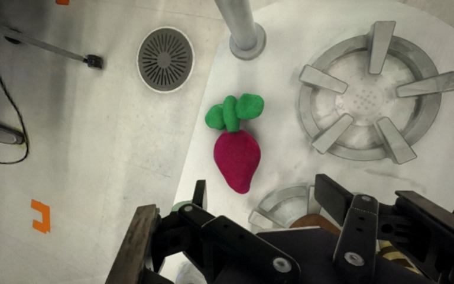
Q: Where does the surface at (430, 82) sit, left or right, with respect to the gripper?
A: right
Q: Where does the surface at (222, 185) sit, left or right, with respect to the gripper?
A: left
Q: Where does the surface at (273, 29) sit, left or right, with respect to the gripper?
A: right
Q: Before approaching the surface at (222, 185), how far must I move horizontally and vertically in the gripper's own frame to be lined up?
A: 2.7 cm to the left and 4.9 cm down
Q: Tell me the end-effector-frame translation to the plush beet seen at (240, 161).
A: 0.9 cm to the left, 0.3 cm up and 4.1 cm forward
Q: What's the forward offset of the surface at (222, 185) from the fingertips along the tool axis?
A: 8.9 cm
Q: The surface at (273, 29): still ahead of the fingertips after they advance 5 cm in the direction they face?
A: yep
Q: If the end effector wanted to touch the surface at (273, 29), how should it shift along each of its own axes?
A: 3.4 cm to the right, 14.4 cm up and 9.9 cm forward
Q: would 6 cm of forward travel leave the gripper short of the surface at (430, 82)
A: nope
